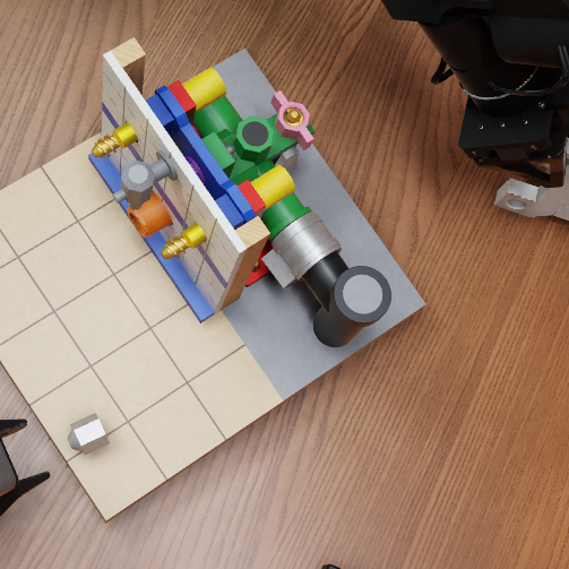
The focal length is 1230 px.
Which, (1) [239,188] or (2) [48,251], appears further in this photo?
(2) [48,251]

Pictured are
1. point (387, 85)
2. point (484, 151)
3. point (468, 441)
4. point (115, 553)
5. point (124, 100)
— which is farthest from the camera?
point (387, 85)

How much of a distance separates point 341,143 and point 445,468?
28.2cm

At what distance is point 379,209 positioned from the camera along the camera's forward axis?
1.02 m

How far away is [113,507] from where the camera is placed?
89.2 centimetres

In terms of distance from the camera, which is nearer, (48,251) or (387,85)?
(48,251)

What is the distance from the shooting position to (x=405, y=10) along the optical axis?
0.77 metres

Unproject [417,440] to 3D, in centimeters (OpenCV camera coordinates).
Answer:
(10.6, 12.4, 97.4)

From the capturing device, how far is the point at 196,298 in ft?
3.05

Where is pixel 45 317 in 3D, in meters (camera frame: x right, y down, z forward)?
(-0.179, 0.025, 0.919)

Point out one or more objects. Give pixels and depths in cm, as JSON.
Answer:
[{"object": "nut", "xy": [91, 430], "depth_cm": 88.1}]

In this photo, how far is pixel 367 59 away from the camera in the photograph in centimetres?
104.9

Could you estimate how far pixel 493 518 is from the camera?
967 mm

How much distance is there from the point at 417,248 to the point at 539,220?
0.360 ft

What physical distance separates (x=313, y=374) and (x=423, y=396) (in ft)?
0.33

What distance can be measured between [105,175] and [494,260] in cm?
32.8

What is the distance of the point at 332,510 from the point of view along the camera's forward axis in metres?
0.95

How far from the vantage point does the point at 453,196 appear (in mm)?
1030
